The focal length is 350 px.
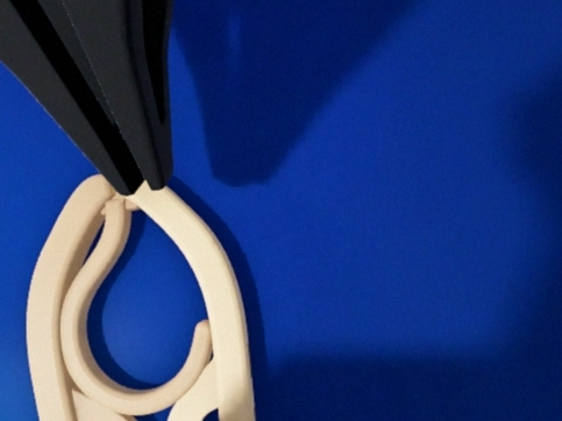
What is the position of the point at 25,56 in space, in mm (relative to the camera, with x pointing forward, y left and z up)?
(64, 45, 26)

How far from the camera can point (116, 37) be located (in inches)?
2.52

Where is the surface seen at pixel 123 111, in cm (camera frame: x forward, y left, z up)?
(7.3, 3.2, 1.9)

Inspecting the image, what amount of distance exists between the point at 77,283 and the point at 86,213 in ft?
0.075

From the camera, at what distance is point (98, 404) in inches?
4.14

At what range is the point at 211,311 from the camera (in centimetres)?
10.9

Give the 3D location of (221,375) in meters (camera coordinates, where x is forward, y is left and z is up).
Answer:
(0.105, 0.019, -0.052)

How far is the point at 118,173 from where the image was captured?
0.272 ft

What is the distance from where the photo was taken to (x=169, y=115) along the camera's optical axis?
0.319 ft

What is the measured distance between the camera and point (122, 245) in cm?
11.8

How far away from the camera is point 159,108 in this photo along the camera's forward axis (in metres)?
0.091

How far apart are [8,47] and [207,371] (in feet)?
0.310

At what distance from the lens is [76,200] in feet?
0.382

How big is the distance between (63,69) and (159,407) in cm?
9.5

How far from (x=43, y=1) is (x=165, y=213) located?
6.2cm

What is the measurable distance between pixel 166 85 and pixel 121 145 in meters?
0.021

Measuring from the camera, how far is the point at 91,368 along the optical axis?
0.354 feet
